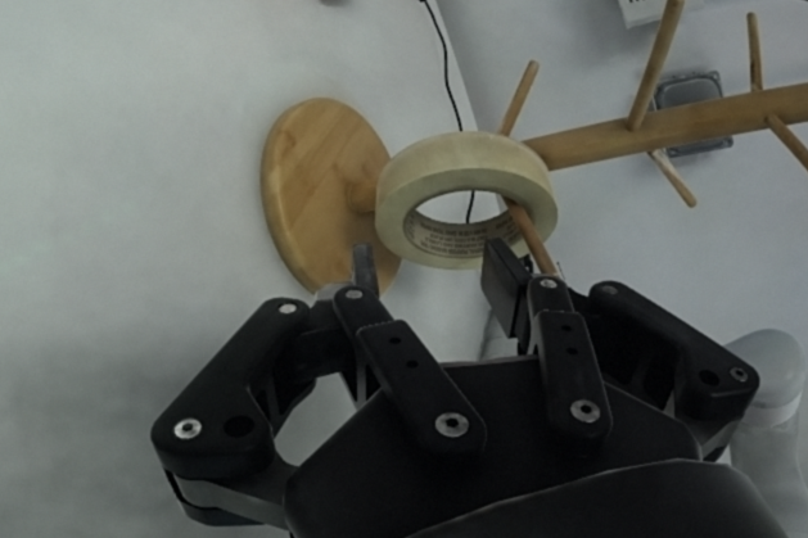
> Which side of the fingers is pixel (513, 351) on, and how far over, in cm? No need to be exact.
16 centimeters to the right
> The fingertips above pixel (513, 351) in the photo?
yes
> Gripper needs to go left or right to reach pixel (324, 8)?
left
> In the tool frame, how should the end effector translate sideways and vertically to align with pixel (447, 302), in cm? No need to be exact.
8 centimeters to the right; 18 centimeters down
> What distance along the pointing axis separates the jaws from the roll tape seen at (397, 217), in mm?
101 millimeters
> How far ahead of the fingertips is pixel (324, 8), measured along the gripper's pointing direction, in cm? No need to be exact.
28 centimeters
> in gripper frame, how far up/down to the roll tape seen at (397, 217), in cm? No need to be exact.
2 centimeters down
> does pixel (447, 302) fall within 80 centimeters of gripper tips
yes
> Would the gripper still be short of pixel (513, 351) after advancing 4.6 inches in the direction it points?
yes
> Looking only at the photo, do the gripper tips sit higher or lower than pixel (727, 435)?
higher
